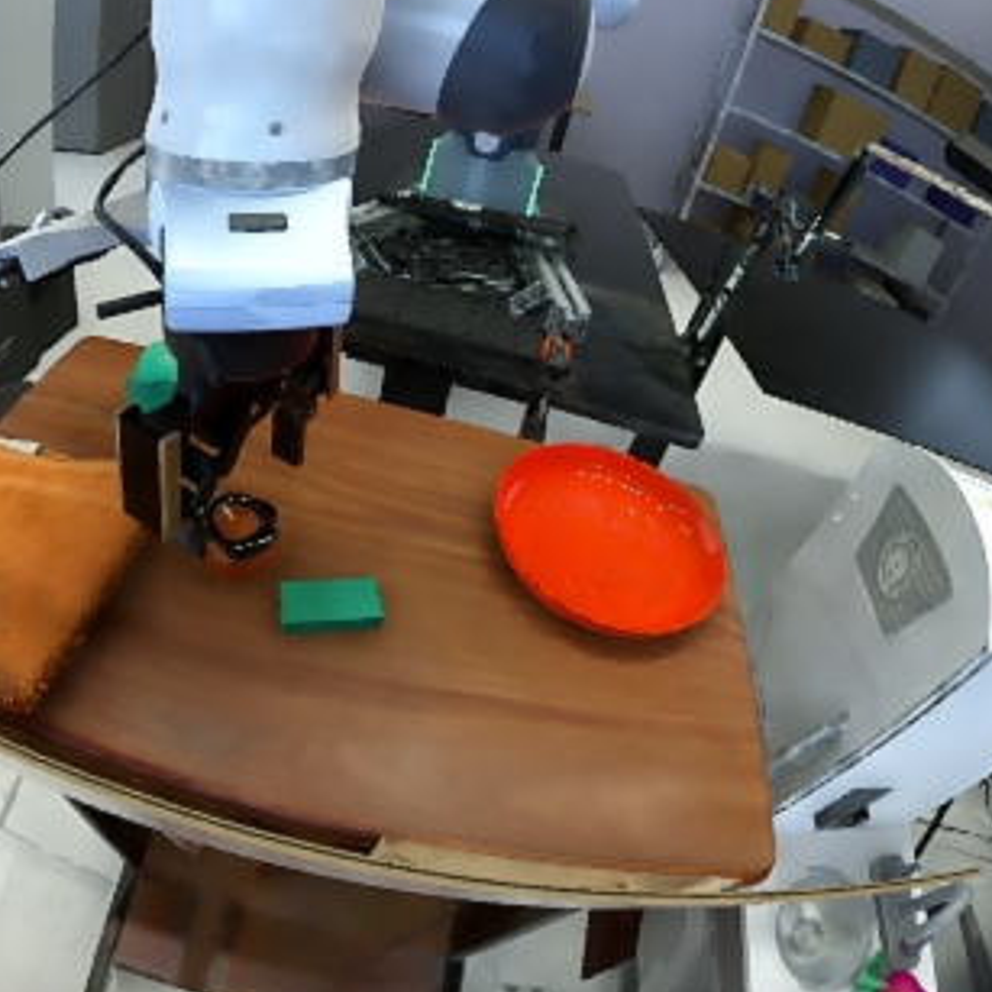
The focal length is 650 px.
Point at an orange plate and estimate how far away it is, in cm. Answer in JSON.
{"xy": [634, 573], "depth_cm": 45.7}
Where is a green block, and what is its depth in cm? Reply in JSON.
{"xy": [321, 605], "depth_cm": 36.6}
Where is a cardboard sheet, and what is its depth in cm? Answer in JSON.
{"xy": [247, 838], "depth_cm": 13.6}
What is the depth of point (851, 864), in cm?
60.0
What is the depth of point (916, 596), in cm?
45.6
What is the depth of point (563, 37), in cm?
22.5
